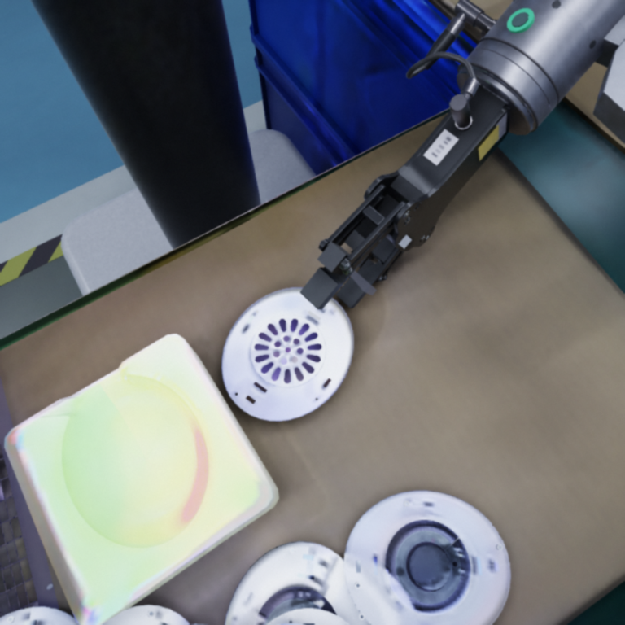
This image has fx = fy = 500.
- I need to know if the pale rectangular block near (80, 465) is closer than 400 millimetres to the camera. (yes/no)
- Yes
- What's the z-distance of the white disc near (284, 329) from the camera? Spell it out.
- Three hundred forty-four millimetres
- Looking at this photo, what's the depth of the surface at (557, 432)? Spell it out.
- Three hundred twenty-seven millimetres
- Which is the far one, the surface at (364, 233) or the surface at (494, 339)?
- The surface at (494, 339)
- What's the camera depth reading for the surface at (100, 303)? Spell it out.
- Three hundred sixty-five millimetres
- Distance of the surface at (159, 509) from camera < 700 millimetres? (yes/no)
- Yes
